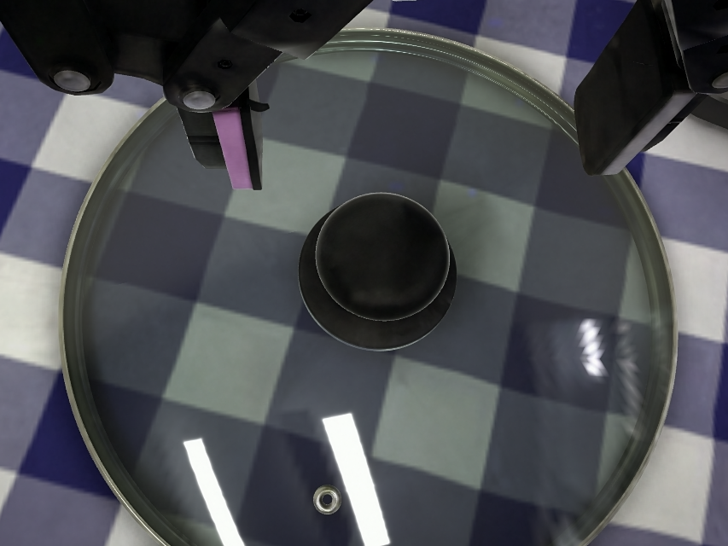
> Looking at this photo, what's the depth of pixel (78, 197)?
291 millimetres, roughly.
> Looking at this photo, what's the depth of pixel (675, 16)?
95 millimetres, roughly.
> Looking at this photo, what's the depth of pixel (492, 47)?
330 millimetres, roughly.
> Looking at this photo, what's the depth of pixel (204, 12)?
98 millimetres, roughly.
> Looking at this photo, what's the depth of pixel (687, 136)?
323 millimetres, roughly.
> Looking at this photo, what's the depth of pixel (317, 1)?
86 millimetres, roughly.
